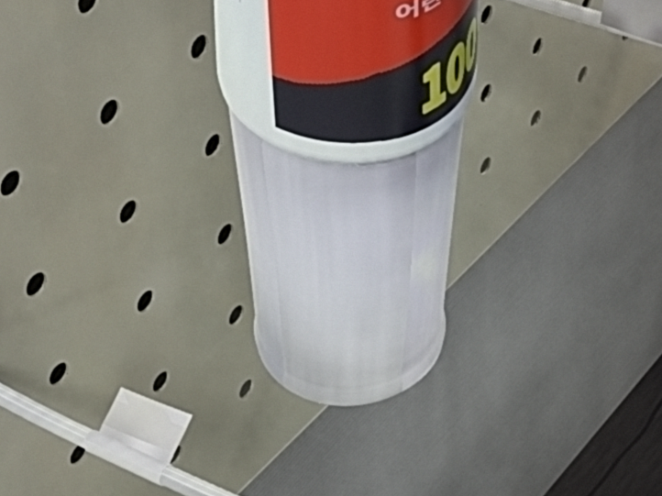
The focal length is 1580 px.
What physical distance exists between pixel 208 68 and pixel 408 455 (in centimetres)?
29.5

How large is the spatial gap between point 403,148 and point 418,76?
0.011 meters

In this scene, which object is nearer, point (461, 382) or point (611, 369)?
point (461, 382)

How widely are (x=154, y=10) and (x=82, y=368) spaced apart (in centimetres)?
8.8

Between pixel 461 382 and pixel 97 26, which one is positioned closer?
pixel 97 26

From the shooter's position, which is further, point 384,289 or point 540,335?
point 540,335

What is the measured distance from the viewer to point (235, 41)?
0.636ft

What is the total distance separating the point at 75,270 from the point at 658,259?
474mm

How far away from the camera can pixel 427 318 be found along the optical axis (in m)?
0.231

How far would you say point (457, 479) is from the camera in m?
0.679

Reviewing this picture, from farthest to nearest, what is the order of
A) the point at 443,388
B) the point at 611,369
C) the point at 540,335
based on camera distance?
the point at 611,369 → the point at 540,335 → the point at 443,388

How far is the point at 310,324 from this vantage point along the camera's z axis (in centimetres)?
22.5

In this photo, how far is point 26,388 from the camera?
1.179 feet

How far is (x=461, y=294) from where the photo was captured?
0.607 metres

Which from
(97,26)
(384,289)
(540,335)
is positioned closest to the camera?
(384,289)

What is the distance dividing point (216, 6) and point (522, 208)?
350 mm

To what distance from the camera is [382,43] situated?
7.26 inches

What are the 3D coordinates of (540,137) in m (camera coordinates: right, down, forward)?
(0.070, -0.037, 0.526)

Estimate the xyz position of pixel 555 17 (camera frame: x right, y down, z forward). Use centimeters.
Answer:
(7.1, -7.3, 49.9)

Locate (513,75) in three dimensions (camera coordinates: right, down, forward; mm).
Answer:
(57, -54, 492)

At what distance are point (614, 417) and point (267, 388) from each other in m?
0.401

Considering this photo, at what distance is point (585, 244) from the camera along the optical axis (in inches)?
27.18

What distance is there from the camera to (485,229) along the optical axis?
0.520m
